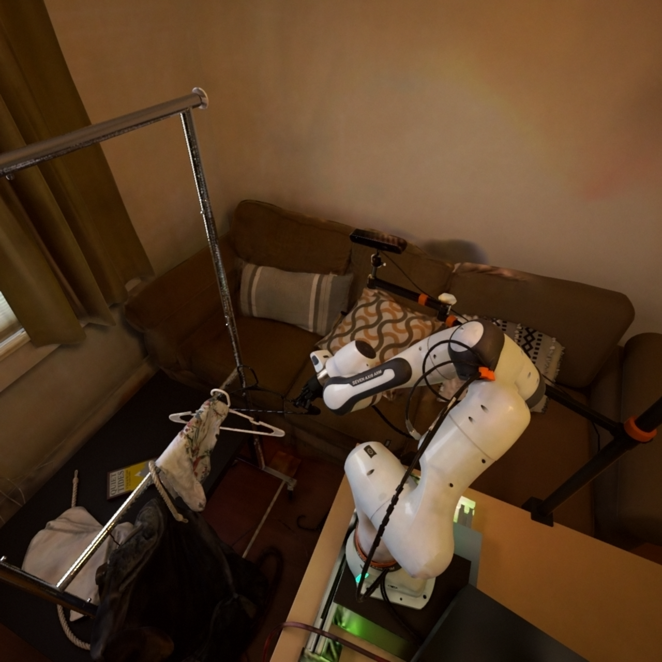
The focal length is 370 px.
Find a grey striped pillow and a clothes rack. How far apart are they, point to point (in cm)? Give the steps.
Grey striped pillow: pixel (312, 297), depth ≈ 185.7 cm
Clothes rack: pixel (64, 142), depth ≈ 52.6 cm
Offset in the image plane ≈ 30.2 cm
Depth offset = 185.7 - 52.6 = 133.1 cm
Straight-line distance = sqrt(offset in the image plane^2 + depth offset^2) = sqrt(30.2^2 + 133.1^2) = 136.5 cm
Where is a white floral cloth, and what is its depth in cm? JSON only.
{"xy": [186, 479], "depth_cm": 107.0}
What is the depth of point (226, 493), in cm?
178.5
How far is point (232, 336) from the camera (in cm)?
112.7
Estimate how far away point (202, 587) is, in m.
1.26
